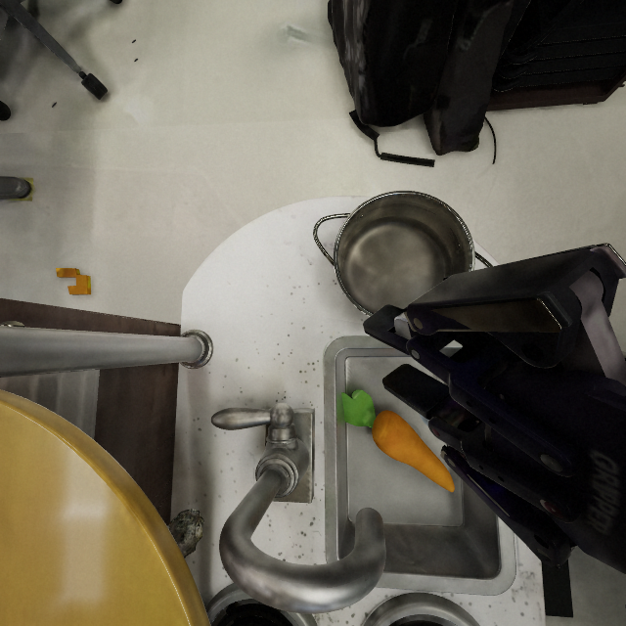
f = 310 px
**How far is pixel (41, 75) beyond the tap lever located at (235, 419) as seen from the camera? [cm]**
85.1 centimeters

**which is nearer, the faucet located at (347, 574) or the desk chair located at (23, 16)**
the faucet

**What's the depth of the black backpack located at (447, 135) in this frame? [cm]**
87.9 centimeters

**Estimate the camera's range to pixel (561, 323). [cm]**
7.4 centimeters

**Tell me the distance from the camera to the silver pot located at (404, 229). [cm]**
35.3 centimeters

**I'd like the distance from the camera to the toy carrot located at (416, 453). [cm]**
35.4 centimeters

